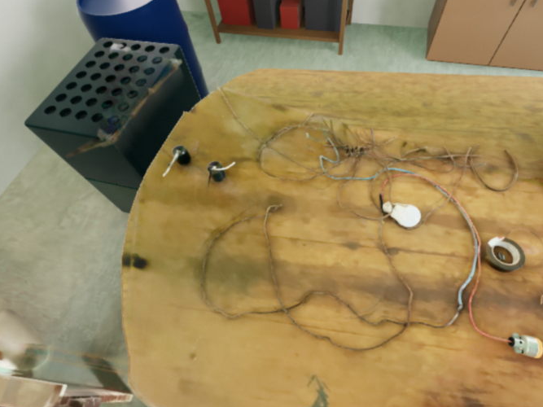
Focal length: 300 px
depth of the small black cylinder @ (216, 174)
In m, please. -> 0.71 metres
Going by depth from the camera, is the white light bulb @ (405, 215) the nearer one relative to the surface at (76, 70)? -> Yes
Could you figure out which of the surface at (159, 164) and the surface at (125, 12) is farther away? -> The surface at (125, 12)
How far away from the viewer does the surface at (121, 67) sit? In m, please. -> 1.32 metres
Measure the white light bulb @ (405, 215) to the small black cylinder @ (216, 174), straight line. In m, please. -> 0.42 metres
